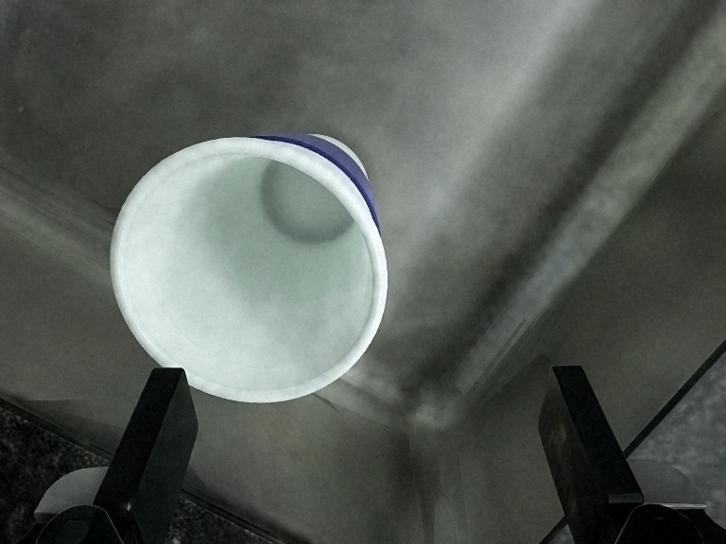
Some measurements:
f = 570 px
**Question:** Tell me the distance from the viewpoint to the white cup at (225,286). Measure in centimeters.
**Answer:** 25.2 cm.

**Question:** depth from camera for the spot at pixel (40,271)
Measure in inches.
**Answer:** 12.0 in.

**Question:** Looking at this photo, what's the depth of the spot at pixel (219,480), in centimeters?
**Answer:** 25.1 cm.

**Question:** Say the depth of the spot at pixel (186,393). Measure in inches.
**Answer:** 5.3 in.

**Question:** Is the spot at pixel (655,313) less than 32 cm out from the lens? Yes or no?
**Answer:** Yes.

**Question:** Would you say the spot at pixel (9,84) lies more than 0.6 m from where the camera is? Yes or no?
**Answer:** No.

